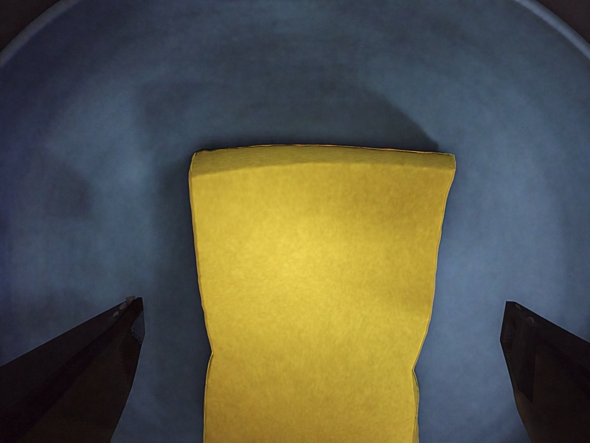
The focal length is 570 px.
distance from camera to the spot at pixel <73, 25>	12.7 cm
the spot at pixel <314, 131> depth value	15.1 cm
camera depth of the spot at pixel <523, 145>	15.0 cm
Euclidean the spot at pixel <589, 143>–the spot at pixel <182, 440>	15.6 cm
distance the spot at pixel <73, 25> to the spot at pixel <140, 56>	1.9 cm
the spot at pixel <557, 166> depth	15.0 cm
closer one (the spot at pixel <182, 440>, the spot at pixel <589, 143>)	the spot at pixel <589, 143>
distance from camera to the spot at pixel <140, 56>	14.2 cm
